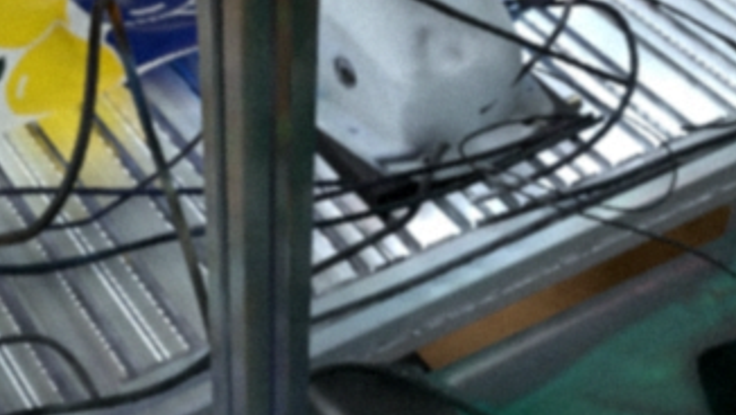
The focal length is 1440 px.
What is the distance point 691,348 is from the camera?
3.038 feet

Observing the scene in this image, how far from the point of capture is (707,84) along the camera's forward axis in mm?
1070

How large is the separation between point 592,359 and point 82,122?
0.438m

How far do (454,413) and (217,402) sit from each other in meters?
0.242

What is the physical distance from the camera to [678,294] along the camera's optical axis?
0.962 meters

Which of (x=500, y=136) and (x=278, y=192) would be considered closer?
(x=278, y=192)

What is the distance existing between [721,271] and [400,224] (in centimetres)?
22.3

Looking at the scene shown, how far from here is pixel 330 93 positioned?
1.003 metres

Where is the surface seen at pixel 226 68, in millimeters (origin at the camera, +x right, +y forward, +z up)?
(-46, 465, 45)

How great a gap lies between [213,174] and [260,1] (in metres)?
0.085

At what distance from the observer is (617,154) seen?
100.6 centimetres

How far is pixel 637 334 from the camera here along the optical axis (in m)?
0.933

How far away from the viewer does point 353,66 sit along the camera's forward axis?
96.7 cm

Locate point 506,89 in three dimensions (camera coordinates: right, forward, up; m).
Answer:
(0.093, 0.973, 0.080)

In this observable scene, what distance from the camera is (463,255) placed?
0.918 m

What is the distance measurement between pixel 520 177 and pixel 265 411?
1.325 feet

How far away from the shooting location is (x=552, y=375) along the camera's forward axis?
0.905m

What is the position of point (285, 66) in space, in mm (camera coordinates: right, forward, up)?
(-27, 476, 47)

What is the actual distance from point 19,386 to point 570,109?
0.424 meters
